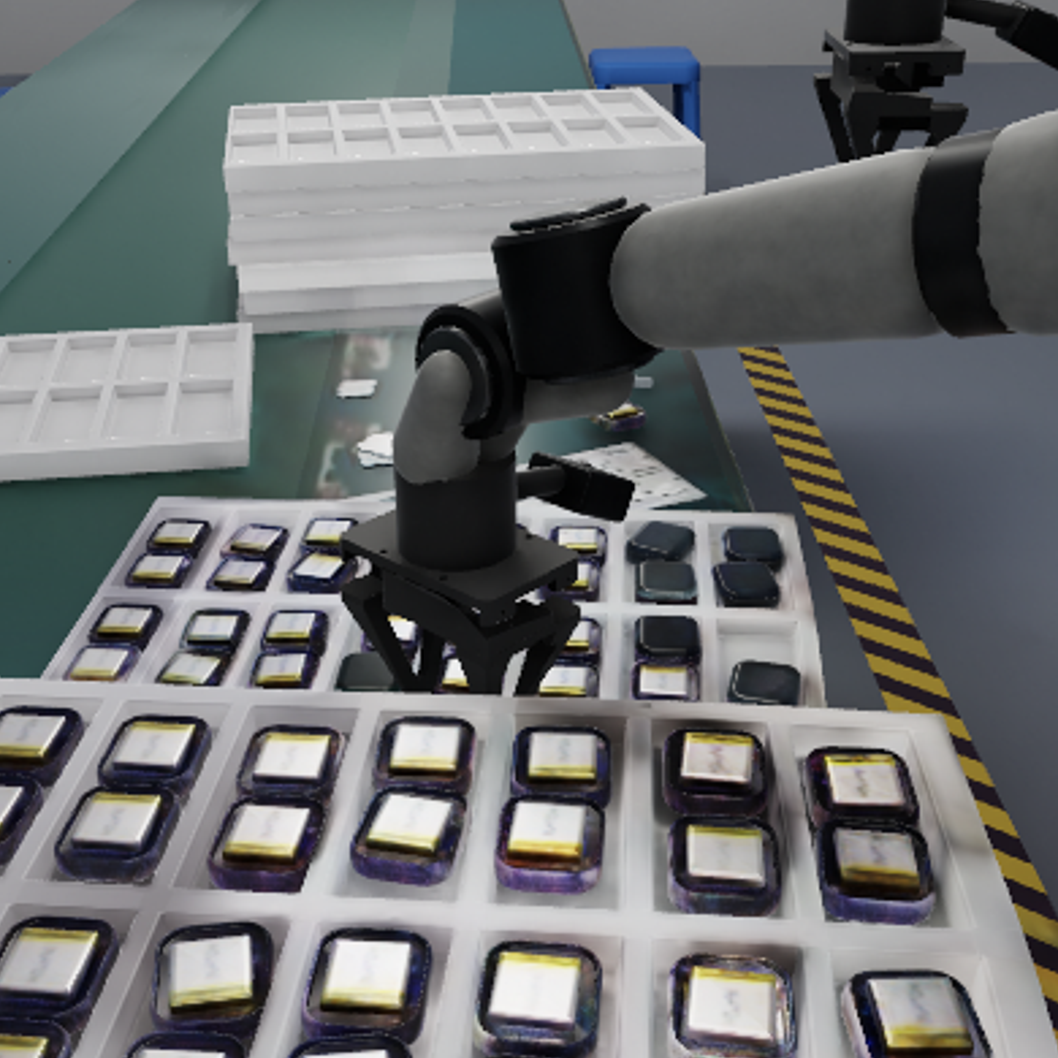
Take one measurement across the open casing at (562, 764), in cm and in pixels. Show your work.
Actual size ~ 3.9 cm
Edge pixels: (513, 761), (612, 768)
Size in the image = sqrt((612 - 513)**2 + (768 - 761)**2) = 99 px
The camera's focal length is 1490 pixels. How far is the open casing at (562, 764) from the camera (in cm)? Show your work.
Distance = focal length * actual size / size in the image = 1490 * 3.9 / 99 = 58.7 cm
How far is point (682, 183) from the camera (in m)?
1.398
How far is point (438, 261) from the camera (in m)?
1.402
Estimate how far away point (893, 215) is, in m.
0.471
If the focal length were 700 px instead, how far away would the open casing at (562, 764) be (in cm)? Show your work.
Distance = focal length * actual size / size in the image = 700 * 3.9 / 99 = 27.6 cm
